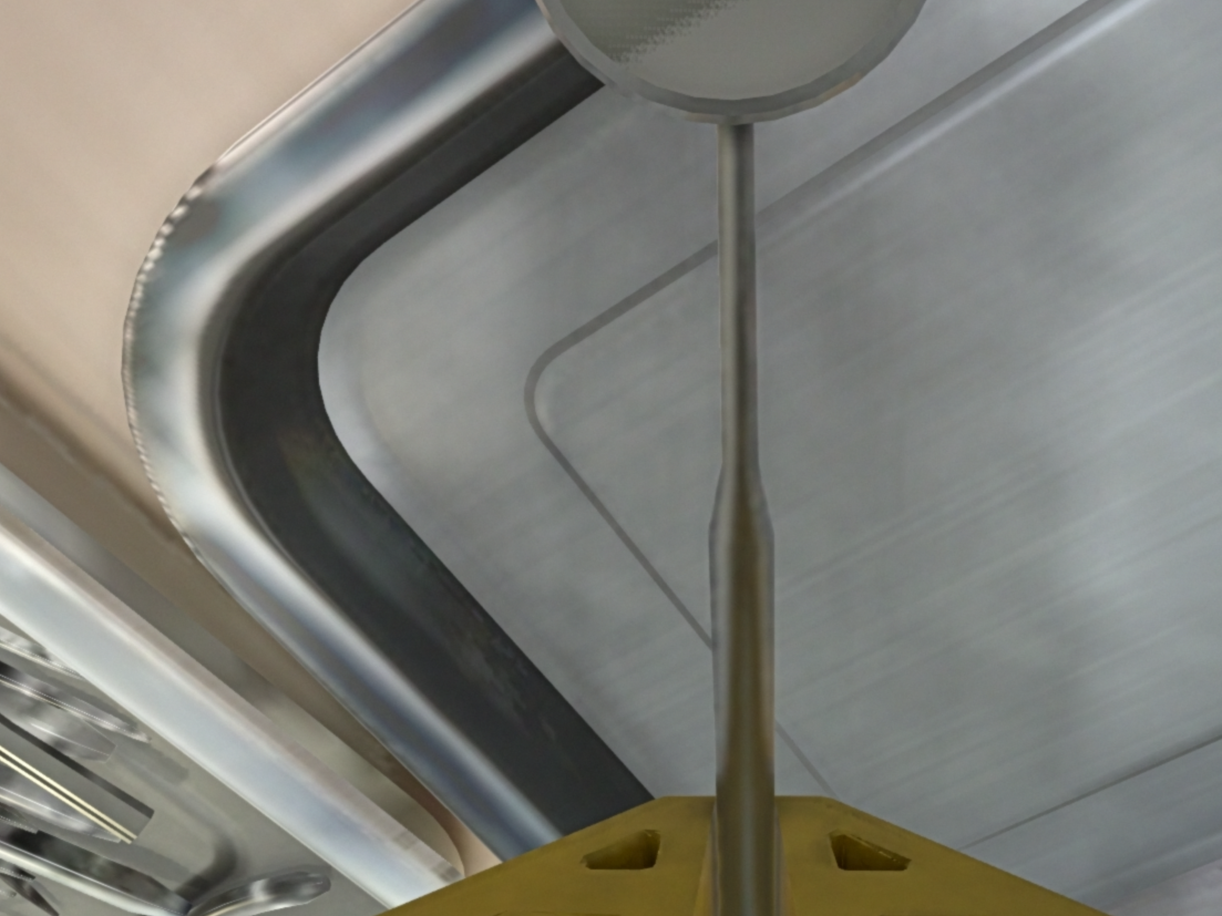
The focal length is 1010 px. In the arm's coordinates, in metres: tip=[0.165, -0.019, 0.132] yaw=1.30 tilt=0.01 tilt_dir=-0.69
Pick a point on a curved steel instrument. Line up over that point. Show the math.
Curved steel instrument: at (263, 899)
Where the gripper would land: (746, 517)
Error right in the picture ≈ -0.086 m
Error up in the picture ≈ -0.077 m
Picture right, in the arm's axes = (cos(yaw), sin(yaw)) = (cos(1.30), sin(1.30)) = (0.267, 0.964)
Picture up, in the arm's axes = (-sin(yaw), cos(yaw)) = (-0.964, 0.267)
Move = error right × picture right + error up × picture up = -0.086 × (0.267, 0.964) + (-0.077) × (-0.964, 0.267) = (0.051, -0.103) m
Goal = tip + move = (0.165, -0.019) + (0.051, -0.103) = (0.216, -0.122) m
Length of the move = √(0.051² + (-0.103)²) = 0.115 m
Lined up before the move (within 0.02 m)? 0.115 ≥ 0.02, so no
